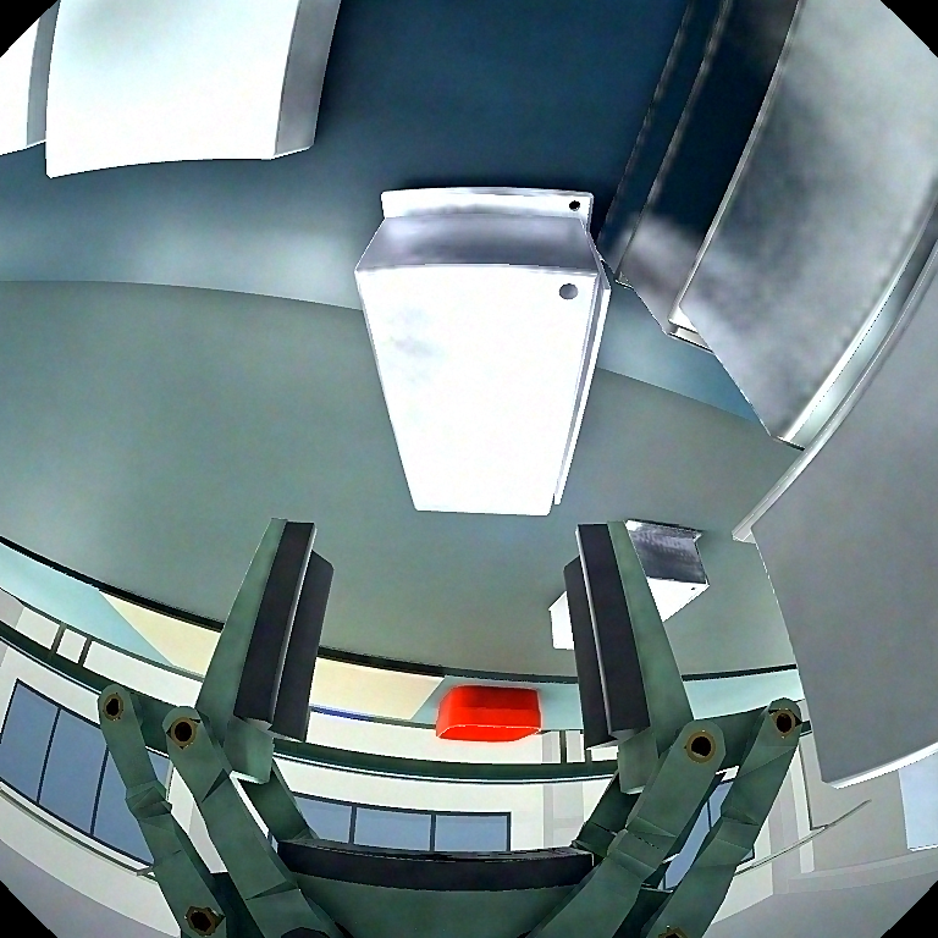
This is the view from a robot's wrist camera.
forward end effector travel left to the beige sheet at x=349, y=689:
7cm
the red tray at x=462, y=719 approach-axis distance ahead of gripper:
3cm
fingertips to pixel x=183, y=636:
44cm
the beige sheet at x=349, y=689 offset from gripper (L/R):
13cm to the left
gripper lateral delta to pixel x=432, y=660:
3cm to the left
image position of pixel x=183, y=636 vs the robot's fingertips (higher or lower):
lower
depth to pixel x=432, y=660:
38cm
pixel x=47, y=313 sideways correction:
19cm to the left
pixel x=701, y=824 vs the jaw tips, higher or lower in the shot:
lower
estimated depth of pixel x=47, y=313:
12cm
